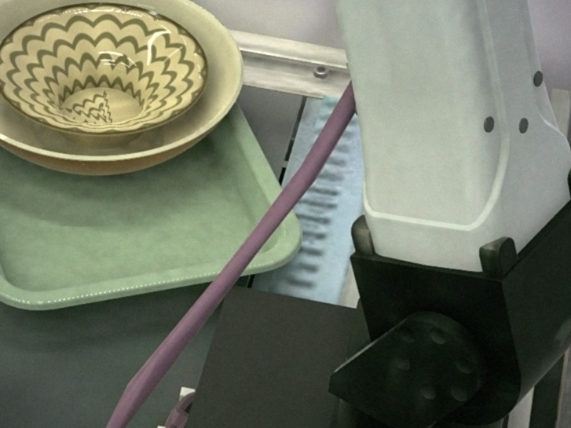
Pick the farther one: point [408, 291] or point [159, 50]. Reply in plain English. Looks like point [159, 50].
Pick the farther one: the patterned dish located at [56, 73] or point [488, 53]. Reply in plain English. Looks like the patterned dish located at [56, 73].
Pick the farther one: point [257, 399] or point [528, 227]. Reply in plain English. Looks like point [257, 399].
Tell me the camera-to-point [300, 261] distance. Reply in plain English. About 95 centimeters from the camera.
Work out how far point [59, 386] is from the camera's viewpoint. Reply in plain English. That's 87 centimeters.
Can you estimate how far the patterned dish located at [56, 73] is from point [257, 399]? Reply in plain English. approx 22 centimeters
